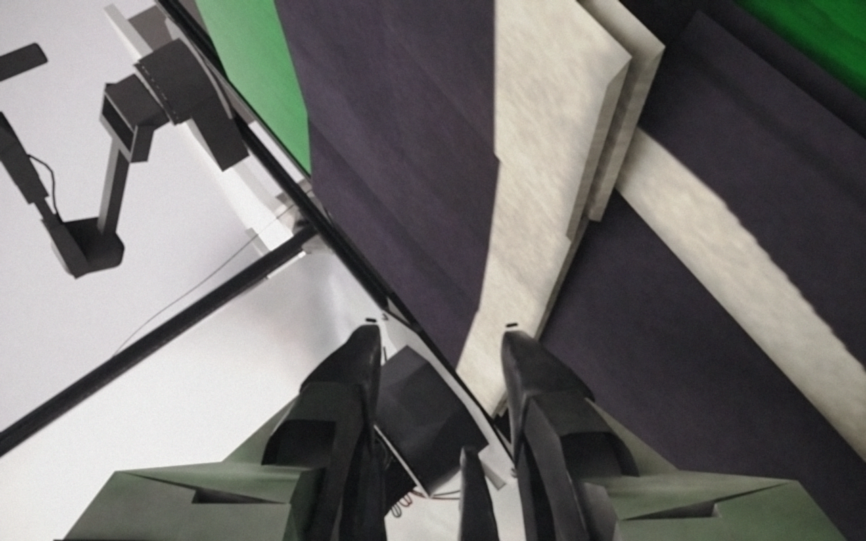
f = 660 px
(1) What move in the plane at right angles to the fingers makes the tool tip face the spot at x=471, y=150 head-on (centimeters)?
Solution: 0.9 right, 3.3 up
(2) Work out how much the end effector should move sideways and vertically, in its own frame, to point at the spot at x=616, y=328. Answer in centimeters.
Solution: 4.9 right, 1.2 down
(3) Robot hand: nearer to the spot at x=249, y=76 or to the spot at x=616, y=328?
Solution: spot at x=616, y=328
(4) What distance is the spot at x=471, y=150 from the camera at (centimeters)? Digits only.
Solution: 17.9
